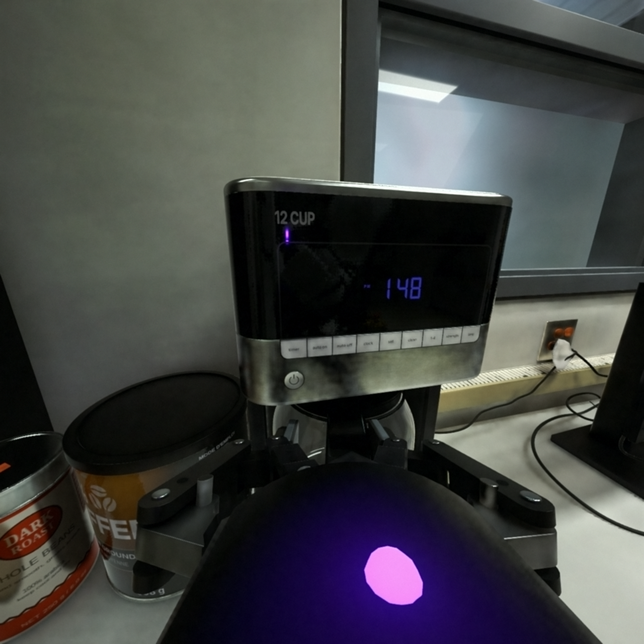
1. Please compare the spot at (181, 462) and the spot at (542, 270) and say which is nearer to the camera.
The spot at (181, 462), by the look of it.
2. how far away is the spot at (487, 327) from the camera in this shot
Roughly 188 millimetres.
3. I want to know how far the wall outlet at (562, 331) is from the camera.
Its depth is about 719 millimetres.
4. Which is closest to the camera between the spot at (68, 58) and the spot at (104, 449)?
The spot at (104, 449) is closer.
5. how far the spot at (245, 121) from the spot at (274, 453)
Around 392 millimetres.
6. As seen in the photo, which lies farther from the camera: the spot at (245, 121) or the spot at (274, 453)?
The spot at (245, 121) is farther.
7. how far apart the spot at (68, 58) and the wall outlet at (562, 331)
Just about 1129 millimetres.
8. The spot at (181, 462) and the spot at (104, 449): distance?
Just about 66 millimetres.
